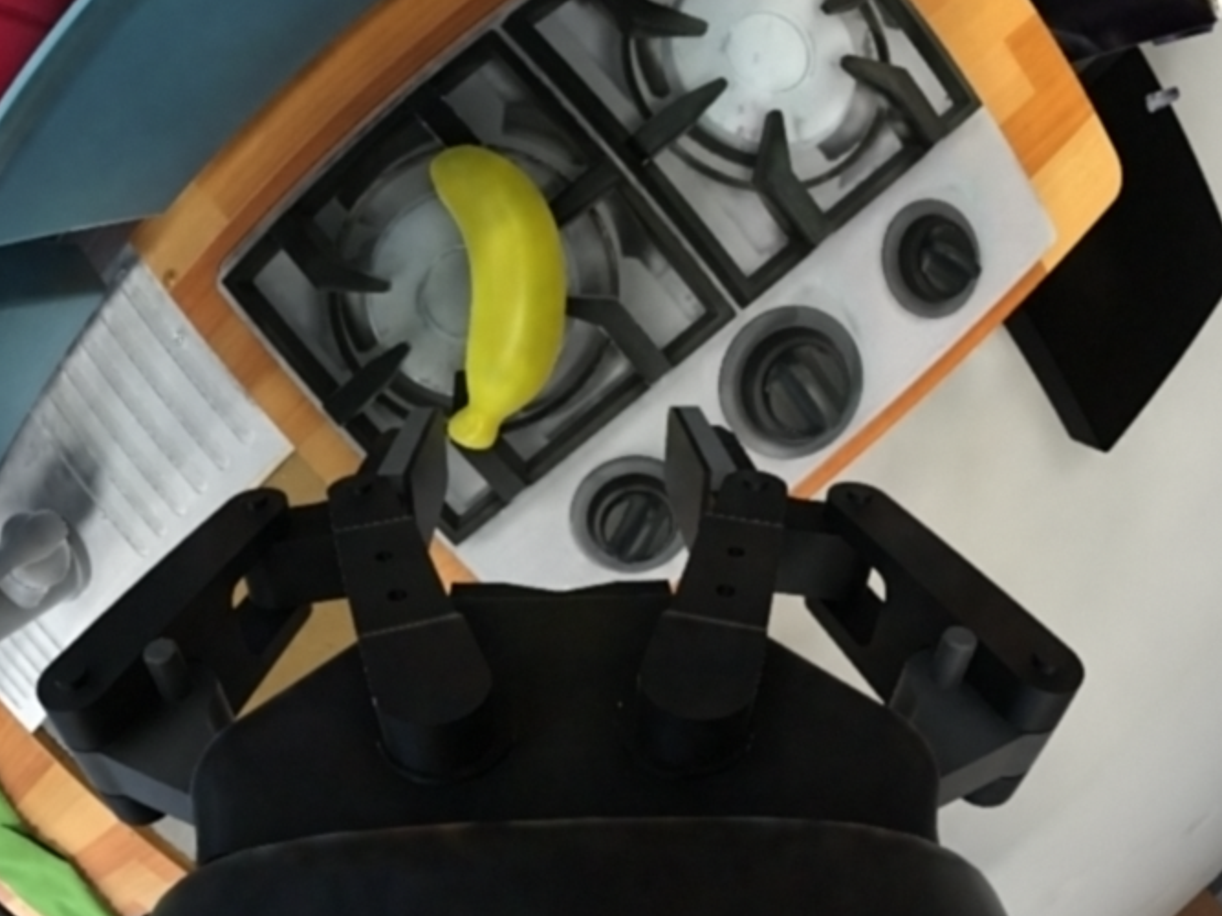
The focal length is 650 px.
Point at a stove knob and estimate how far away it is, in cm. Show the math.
Position in the image: (632, 510)
Edge pixels: (616, 476), (644, 560)
Span in pixels = √((644 - 616)² + (560 - 476)²) = 89 px
Physical span ≈ 3.4 cm
Distance from the camera = focal length × physical span / span in pixels = 650 × 3.4 / 89 = 24.8 cm
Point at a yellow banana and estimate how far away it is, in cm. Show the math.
Position in the image: (519, 281)
Edge pixels: (493, 152), (510, 413)
Span in pixels = √((510 - 493)² + (413 - 152)²) = 262 px
Physical span ≈ 7.9 cm
Distance from the camera = focal length × physical span / span in pixels = 650 × 7.9 / 262 = 19.6 cm
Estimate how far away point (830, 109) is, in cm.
21.3
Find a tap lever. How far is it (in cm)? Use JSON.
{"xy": [41, 532], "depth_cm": 20.3}
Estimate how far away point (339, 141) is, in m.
0.226
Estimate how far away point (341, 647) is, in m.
0.368
